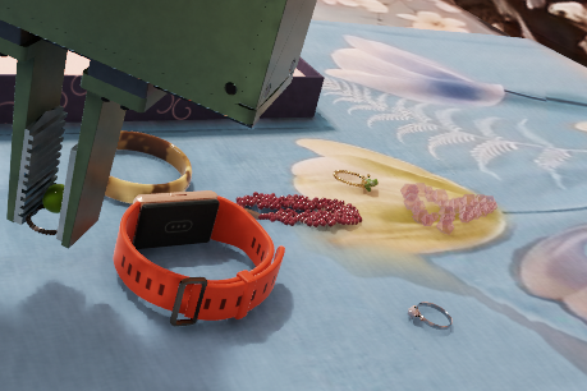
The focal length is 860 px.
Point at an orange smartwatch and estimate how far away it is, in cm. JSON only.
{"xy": [198, 298], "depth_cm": 36.8}
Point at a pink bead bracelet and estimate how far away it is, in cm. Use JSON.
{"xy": [475, 208], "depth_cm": 52.6}
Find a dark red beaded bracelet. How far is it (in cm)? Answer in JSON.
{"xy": [344, 216], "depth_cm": 48.2}
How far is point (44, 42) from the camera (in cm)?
31.9
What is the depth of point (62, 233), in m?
0.349
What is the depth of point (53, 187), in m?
0.365
